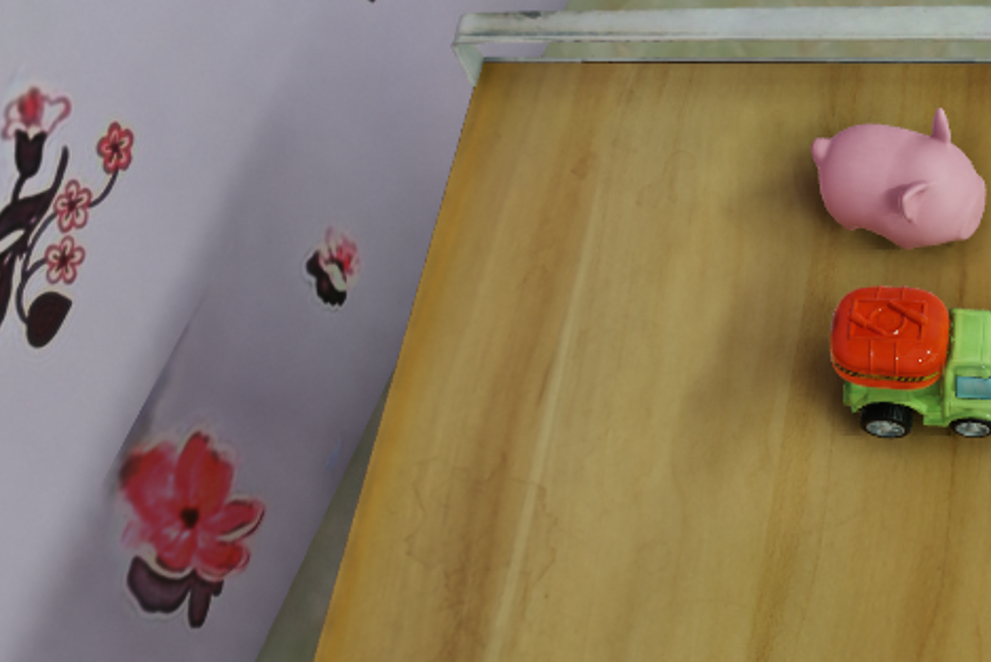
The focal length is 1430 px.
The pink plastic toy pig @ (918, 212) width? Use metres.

0.042 m

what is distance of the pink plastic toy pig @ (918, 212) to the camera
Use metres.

0.394 m

